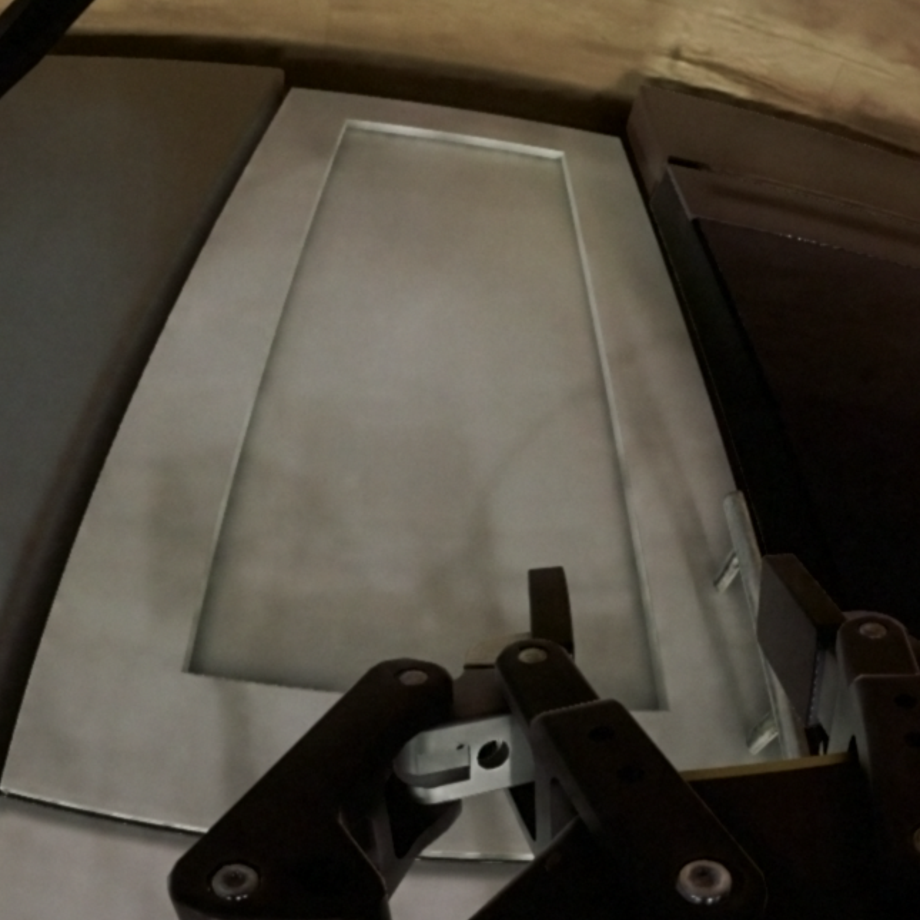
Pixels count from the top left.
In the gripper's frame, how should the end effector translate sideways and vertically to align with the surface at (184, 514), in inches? left 6.5 in, then down 0.9 in
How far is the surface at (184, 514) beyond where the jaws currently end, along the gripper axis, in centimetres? 12.6 cm
